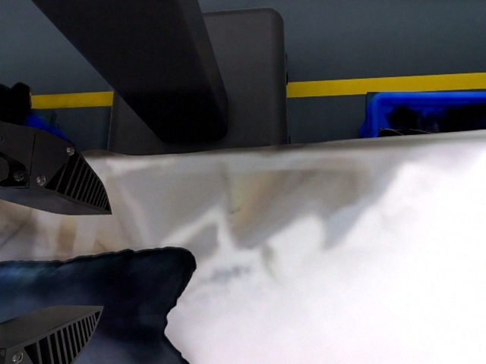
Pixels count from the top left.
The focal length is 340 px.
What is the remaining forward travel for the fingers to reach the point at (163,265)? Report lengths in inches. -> 4.6 in.
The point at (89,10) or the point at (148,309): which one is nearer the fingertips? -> The point at (148,309).
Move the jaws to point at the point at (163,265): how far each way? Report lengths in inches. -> 0.1 in to the right, 0.3 in down.
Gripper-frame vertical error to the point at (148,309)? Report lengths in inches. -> 1.6 in down.
